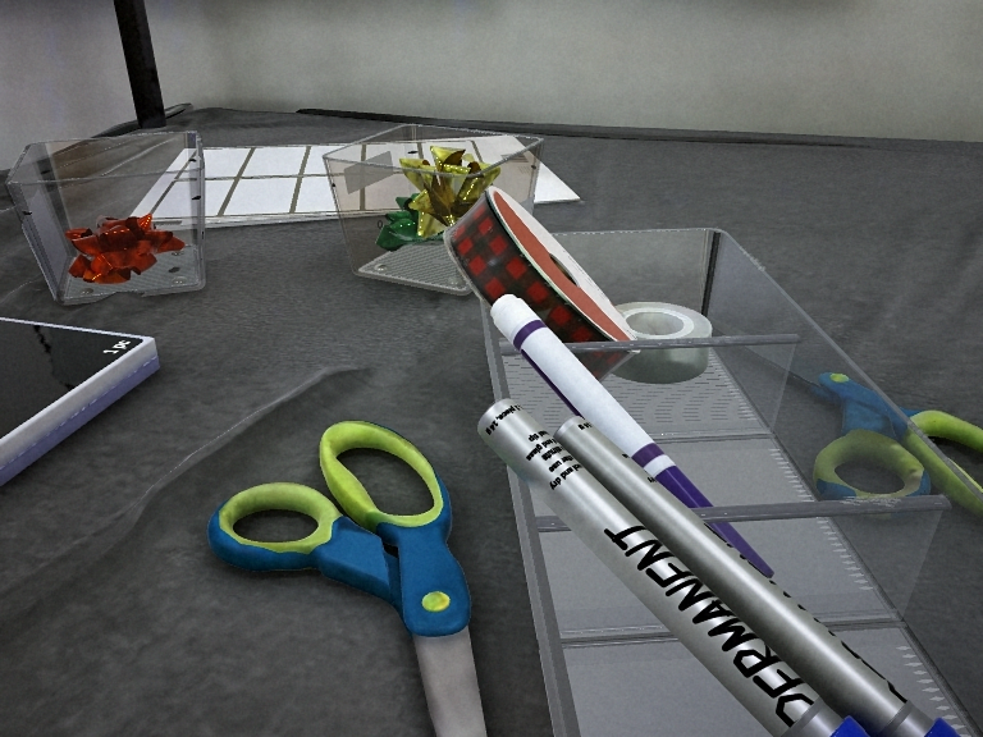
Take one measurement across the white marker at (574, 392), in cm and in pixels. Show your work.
Actual size ≈ 1.4 cm
Edge pixels: (564, 403), (593, 376)
Size in the image = √((593 − 564)² + (403 − 376)²) = 40 px
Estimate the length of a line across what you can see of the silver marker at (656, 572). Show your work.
Actual size ≈ 1.4 cm
Edge pixels: (634, 594), (674, 555)
Size in the image = √((674 − 634)² + (594 − 555)²) = 56 px
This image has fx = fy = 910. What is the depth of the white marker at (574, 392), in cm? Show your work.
Depth = focal length × actual size ÷ size in the image = 910 × 1.4 ÷ 40 = 31.9 cm
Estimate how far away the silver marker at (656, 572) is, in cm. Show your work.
Depth = focal length × actual size ÷ size in the image = 910 × 1.4 ÷ 56 = 22.8 cm
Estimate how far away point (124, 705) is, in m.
0.257
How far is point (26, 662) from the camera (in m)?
0.273
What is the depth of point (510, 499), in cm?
34.5
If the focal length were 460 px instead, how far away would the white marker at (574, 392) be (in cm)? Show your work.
Depth = focal length × actual size ÷ size in the image = 460 × 1.4 ÷ 40 = 16.1 cm
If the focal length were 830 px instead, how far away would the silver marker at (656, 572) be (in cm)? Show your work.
Depth = focal length × actual size ÷ size in the image = 830 × 1.4 ÷ 56 = 20.8 cm
